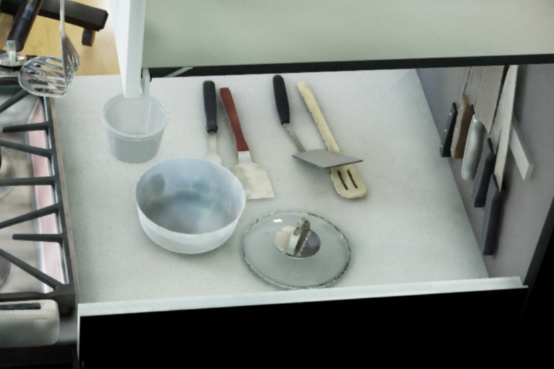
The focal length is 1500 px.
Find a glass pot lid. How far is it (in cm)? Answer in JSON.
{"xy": [308, 244], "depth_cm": 238.8}
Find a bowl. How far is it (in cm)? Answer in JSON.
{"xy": [214, 202], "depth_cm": 246.6}
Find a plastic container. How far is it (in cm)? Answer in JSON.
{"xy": [131, 116], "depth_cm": 255.6}
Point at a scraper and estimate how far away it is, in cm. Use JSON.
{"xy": [246, 172], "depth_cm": 252.4}
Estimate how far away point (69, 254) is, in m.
2.304
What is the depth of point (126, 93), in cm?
185.9
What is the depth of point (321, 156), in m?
2.534
